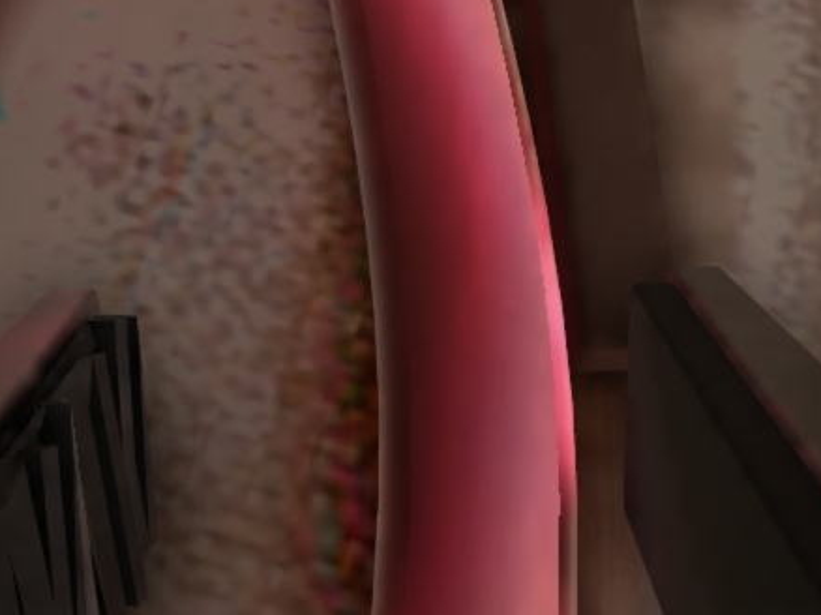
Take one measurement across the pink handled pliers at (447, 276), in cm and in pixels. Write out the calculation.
Actual size ≈ 1.6 cm
Endpoints: (371, 283), (556, 268)
Size in the image = √((556 - 371)² + (283 - 268)²) = 186 px
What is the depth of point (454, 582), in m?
0.082
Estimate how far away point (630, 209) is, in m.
0.099
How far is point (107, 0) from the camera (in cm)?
11.6
